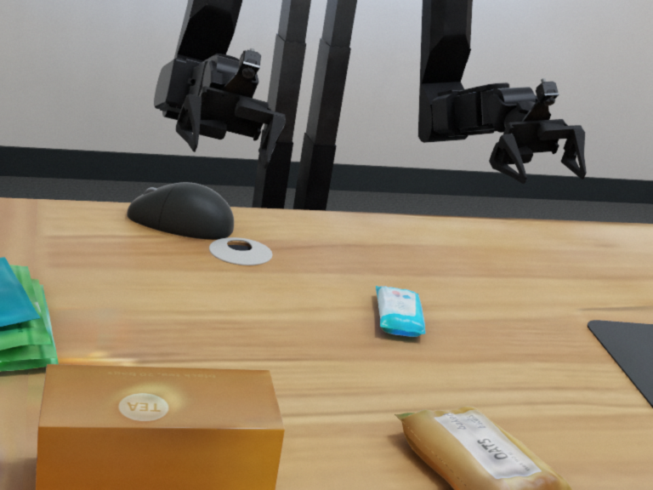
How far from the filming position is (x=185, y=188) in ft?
3.319

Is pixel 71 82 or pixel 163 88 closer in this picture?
pixel 163 88

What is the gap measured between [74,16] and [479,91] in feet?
5.922

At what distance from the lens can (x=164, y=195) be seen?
1.007m

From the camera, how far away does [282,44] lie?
1.815 meters

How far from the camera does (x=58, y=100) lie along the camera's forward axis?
307.0 cm

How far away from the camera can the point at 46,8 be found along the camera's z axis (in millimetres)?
2938

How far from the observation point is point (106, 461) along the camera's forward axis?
55.4 centimetres

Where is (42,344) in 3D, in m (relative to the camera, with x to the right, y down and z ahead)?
(-0.228, 0.080, 0.731)

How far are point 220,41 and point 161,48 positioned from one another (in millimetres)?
1514

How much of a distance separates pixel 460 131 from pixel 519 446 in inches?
43.47

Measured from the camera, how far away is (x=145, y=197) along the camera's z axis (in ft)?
3.339

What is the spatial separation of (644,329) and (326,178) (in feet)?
3.499

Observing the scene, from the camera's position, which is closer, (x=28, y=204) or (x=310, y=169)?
(x=28, y=204)

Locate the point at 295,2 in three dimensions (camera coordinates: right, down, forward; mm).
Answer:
(-60, -473, 1778)

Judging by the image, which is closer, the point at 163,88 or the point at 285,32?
the point at 163,88

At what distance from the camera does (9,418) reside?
25.95 inches
